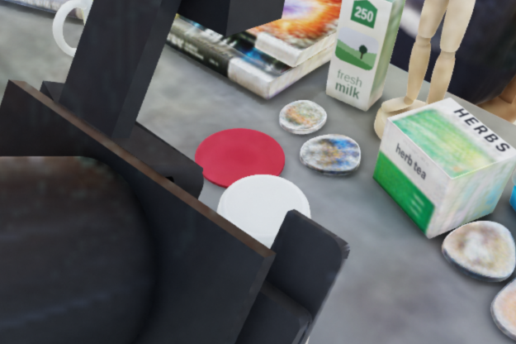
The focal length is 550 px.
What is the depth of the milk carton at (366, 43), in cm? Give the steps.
Physical size ≈ 6.4 cm
Opposite edges: (335, 36), (392, 50)
Size in pixels = √((392 − 335)² + (50 − 36)²) = 59 px
Depth = focal length × physical size ÷ size in pixels = 550 × 6.4 ÷ 59 = 59.7 cm
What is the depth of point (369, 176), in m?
0.527
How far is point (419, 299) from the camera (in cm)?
42.6
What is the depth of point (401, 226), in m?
0.481
